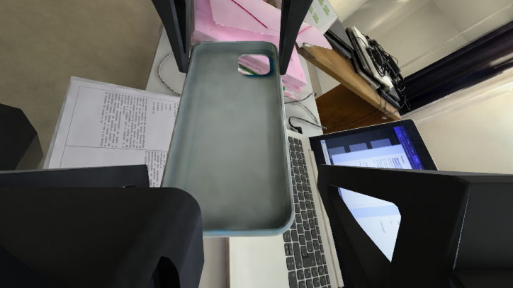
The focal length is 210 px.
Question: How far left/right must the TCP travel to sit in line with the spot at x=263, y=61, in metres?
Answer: 0.048 metres right

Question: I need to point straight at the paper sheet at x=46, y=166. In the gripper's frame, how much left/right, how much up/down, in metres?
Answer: 0.226 metres left; 0.044 metres down

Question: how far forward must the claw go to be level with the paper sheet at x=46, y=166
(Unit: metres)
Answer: Roughly 0.112 metres

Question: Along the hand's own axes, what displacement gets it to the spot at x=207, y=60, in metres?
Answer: 0.028 metres left; 0.071 metres up; 0.089 metres forward

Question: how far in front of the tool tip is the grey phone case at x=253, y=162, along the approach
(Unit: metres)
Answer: Roughly 0.018 metres

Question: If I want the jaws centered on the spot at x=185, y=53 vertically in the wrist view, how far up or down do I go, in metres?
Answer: 0.075 metres up

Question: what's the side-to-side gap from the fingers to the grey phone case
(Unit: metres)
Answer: 0.012 metres right

